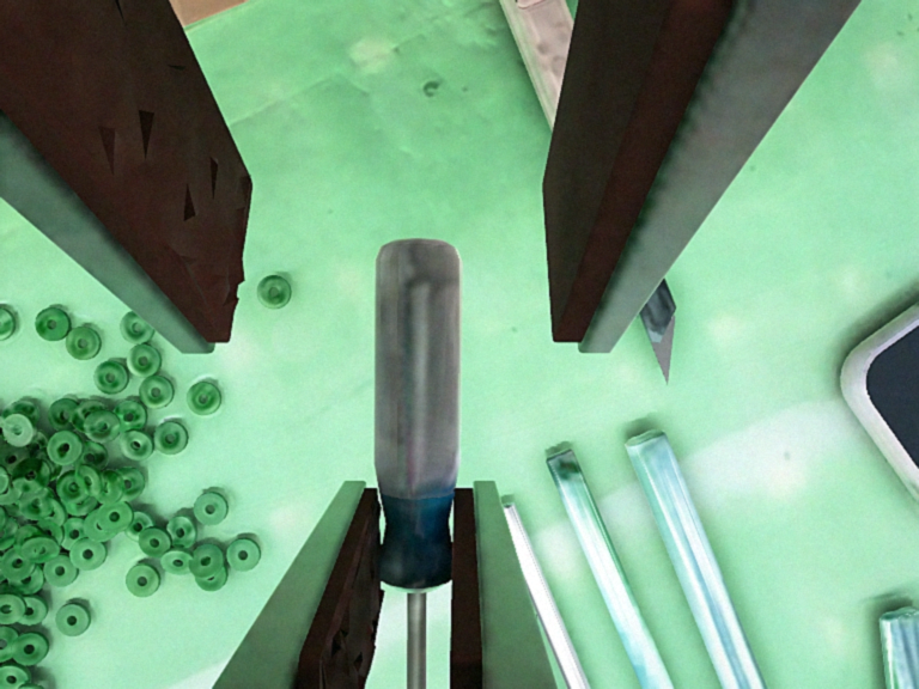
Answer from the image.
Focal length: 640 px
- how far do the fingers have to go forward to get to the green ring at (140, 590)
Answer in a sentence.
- I'd say 84 millimeters.
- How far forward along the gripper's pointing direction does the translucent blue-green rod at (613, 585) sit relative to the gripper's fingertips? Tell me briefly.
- The translucent blue-green rod at (613, 585): 82 millimeters.
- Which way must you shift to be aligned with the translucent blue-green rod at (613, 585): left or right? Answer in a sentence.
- Pretty sure it's right.
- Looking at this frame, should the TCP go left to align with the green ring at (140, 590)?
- Yep
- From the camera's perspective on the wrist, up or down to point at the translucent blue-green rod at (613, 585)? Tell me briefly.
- Down, toward the translucent blue-green rod at (613, 585).
